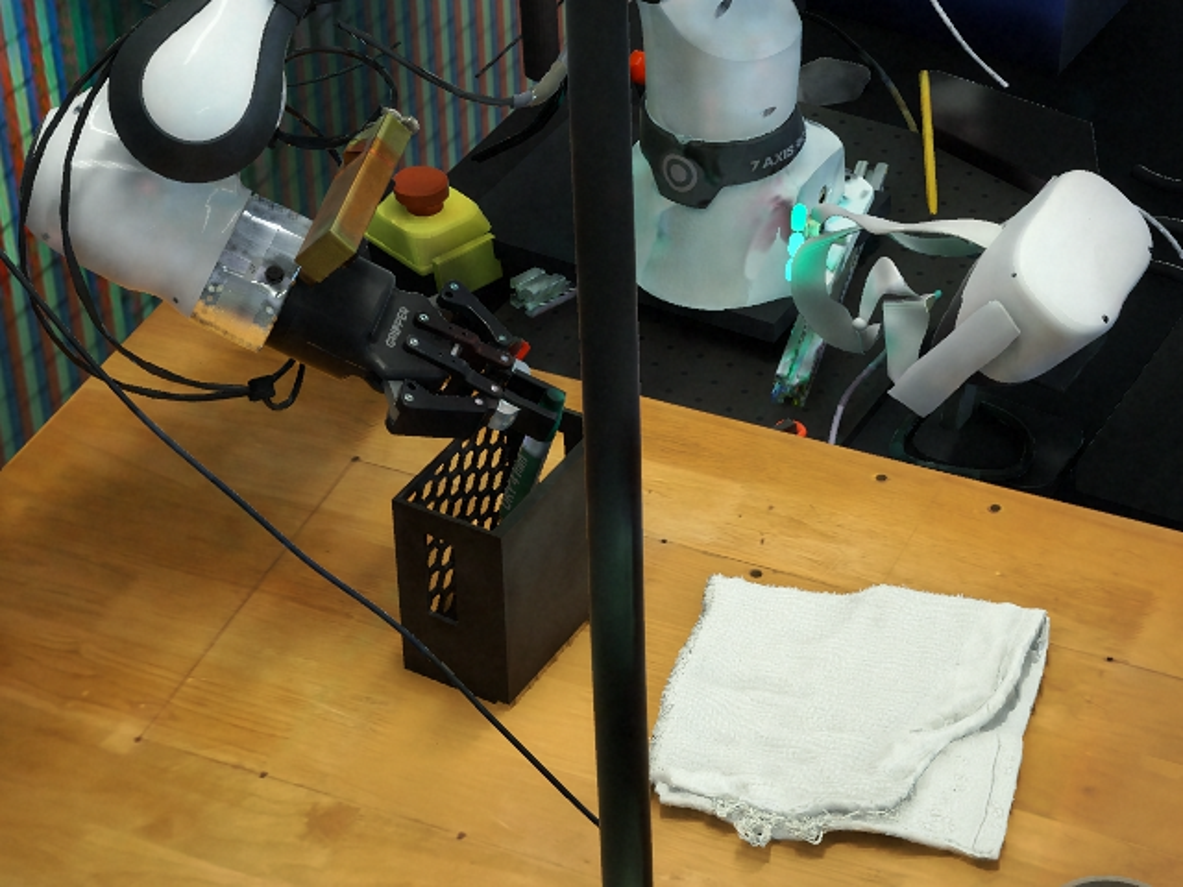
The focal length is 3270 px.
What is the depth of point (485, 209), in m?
2.582
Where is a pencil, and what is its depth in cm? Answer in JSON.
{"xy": [928, 137], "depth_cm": 269.3}
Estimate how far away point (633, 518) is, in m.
1.579
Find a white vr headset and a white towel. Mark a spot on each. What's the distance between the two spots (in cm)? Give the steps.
White vr headset: at (1048, 292), depth: about 222.6 cm
White towel: at (939, 675), depth: about 203.3 cm
Gap across the image: about 26.4 cm
Depth gap = 222.6 - 203.3 = 19.3 cm
Distance = sqrt(gap across the image^2 + depth gap^2) = sqrt(26.4^2 + 19.3^2) = 32.7 cm
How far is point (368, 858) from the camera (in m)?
1.931
